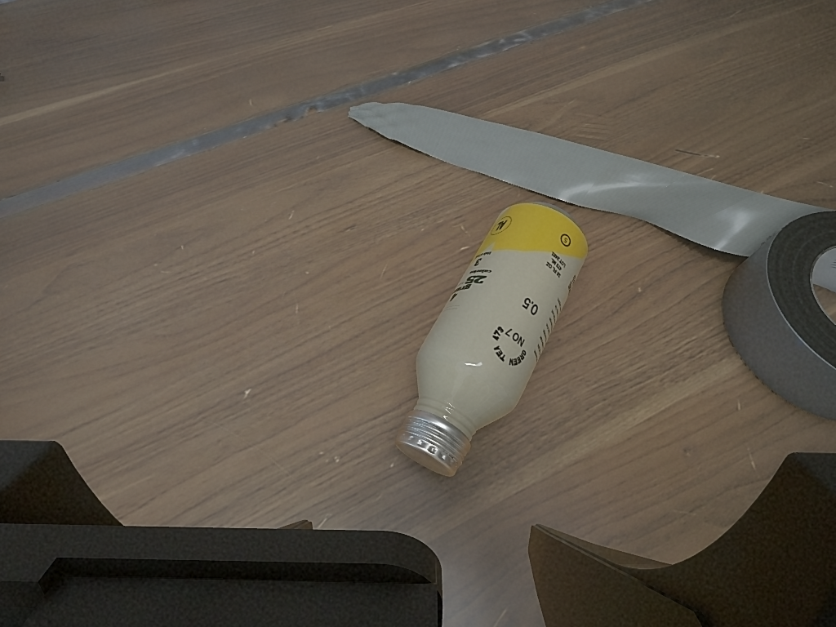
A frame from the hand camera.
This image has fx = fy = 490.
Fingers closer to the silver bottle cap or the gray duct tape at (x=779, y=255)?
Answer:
the silver bottle cap
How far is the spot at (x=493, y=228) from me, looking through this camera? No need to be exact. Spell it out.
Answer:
thirteen inches
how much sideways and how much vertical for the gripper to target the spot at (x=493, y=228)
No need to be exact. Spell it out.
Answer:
right: two inches, up: one inch
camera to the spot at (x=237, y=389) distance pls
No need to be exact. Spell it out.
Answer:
thirteen inches
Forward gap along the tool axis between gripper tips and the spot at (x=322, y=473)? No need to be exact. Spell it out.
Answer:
five inches
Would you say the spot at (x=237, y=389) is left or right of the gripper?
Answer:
left
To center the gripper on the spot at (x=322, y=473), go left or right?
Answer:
left
